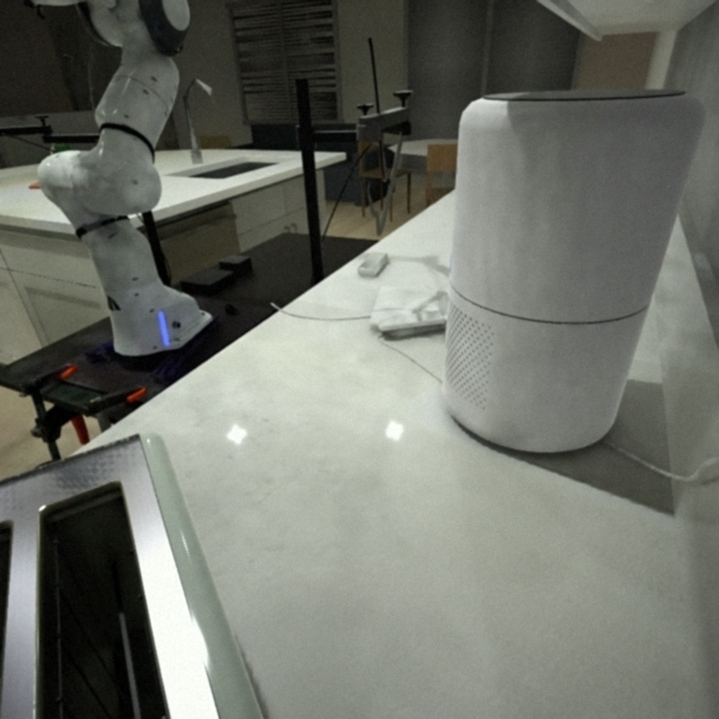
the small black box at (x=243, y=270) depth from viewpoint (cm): 150.9
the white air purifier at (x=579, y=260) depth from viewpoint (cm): 41.9
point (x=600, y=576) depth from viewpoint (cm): 41.5
